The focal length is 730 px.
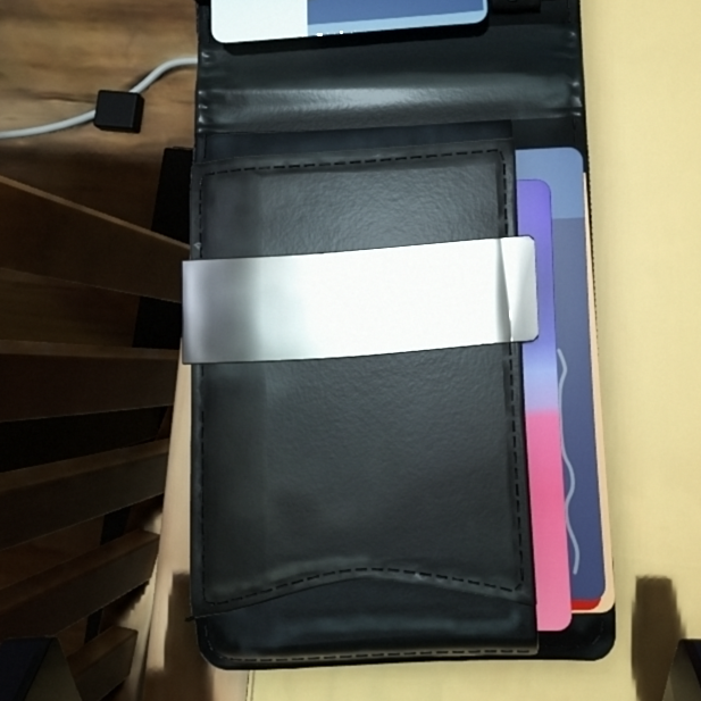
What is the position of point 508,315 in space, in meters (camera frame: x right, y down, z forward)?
(0.030, -0.007, 0.135)

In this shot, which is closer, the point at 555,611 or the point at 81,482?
the point at 555,611

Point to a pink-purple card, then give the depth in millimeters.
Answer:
(551, 592), 137 millimeters

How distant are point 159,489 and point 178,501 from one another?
202 millimetres

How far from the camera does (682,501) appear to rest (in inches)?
5.72

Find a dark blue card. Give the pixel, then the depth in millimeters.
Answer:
[566,197], 136 millimeters

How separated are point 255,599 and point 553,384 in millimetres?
69

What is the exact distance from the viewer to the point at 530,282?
0.437 ft

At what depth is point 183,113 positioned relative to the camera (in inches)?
37.67

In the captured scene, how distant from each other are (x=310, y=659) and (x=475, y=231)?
0.285 feet

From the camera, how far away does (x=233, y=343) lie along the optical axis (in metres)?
0.14

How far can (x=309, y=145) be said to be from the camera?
143 millimetres

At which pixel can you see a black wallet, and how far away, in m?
(399, 306), 0.137 m

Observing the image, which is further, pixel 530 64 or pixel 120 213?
pixel 120 213

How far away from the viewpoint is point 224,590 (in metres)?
0.15

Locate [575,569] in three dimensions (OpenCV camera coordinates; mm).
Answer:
(42, 40, 137)

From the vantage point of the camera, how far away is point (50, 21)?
0.98m

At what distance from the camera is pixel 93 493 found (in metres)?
0.29

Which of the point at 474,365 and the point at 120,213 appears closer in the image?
the point at 474,365

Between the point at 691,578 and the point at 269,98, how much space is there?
0.424ft
